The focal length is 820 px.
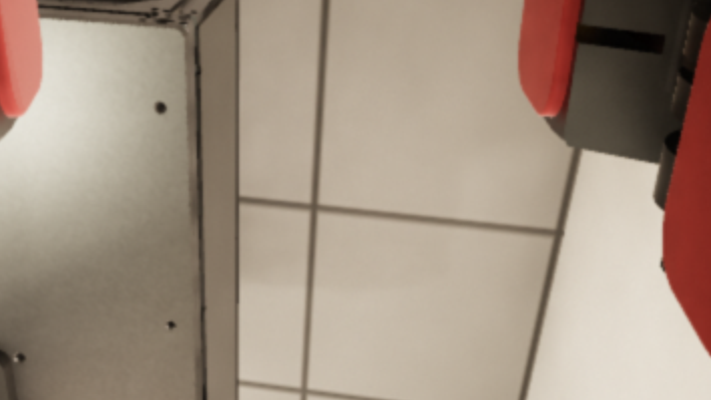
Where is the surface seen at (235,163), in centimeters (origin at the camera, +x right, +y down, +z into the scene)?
(-11.8, -3.6, 80.2)

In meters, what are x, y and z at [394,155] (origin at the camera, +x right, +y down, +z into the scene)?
(0.048, -0.055, 1.033)

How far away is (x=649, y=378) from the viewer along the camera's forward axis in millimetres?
678

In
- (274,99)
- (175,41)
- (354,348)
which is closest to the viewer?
(175,41)

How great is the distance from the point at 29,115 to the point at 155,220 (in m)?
0.125

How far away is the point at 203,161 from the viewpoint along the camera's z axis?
0.651 m

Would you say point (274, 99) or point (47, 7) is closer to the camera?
point (47, 7)

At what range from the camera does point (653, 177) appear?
726 mm

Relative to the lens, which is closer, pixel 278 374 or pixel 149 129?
pixel 149 129

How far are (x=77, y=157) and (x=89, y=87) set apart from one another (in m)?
0.061

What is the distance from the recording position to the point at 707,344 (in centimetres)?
8.4

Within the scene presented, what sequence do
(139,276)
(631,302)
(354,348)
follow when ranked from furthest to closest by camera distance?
1. (354,348)
2. (631,302)
3. (139,276)

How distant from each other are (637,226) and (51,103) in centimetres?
51.3

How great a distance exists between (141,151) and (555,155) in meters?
0.569

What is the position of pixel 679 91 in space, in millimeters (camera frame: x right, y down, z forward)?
(45, -15, 118)

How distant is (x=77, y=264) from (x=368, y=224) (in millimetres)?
484

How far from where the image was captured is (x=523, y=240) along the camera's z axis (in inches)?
42.17

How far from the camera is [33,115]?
0.606m

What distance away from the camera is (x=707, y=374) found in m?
0.564

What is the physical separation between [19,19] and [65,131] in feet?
1.638

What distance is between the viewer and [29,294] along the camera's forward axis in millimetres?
684

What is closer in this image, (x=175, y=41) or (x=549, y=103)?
(x=549, y=103)

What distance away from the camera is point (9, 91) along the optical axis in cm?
13.1
